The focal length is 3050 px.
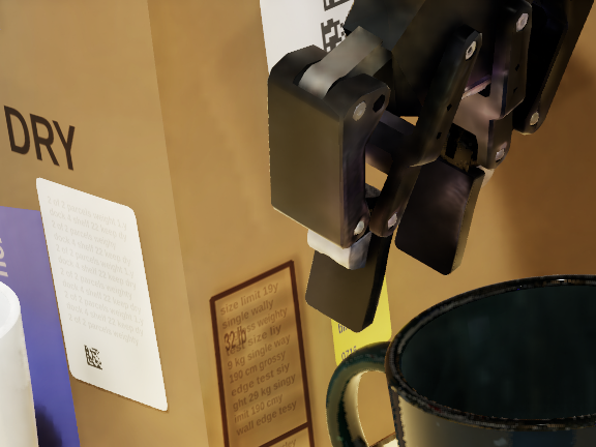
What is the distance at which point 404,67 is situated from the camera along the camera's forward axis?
861mm

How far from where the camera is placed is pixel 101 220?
100.5 centimetres

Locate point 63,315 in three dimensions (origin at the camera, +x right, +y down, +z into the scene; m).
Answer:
(-0.080, 0.031, 1.045)

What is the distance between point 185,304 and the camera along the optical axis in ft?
3.24

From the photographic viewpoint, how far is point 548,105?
0.95 meters

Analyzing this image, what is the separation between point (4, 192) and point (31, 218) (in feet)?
0.05

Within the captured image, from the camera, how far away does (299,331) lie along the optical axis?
1024 millimetres

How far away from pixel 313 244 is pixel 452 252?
2.55 inches

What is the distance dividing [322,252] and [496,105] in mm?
69

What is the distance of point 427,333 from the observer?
0.95 metres

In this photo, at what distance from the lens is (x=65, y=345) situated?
3.450ft

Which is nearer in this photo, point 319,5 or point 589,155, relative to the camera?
point 319,5

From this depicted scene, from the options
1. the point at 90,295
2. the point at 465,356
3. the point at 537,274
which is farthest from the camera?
the point at 537,274

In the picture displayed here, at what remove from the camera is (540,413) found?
0.98 meters

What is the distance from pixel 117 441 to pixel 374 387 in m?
0.09

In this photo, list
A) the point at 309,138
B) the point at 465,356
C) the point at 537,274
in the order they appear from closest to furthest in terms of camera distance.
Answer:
the point at 309,138 → the point at 465,356 → the point at 537,274

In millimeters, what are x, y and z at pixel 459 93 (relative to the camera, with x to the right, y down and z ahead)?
(47, -37, 878)

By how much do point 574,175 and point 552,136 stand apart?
0.02m

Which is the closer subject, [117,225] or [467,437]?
[467,437]

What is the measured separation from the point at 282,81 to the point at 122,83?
137 millimetres

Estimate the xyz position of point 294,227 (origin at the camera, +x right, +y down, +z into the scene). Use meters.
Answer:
(-0.001, 0.001, 1.010)

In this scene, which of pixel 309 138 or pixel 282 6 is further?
pixel 282 6

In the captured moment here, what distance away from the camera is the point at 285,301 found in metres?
1.01
